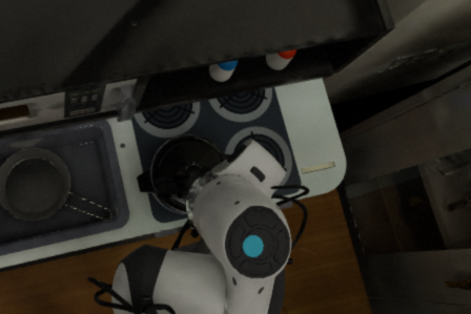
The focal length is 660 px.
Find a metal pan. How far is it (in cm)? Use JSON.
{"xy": [36, 181], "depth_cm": 113.6}
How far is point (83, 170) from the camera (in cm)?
115.3
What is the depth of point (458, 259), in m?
1.393
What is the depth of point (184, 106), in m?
1.139
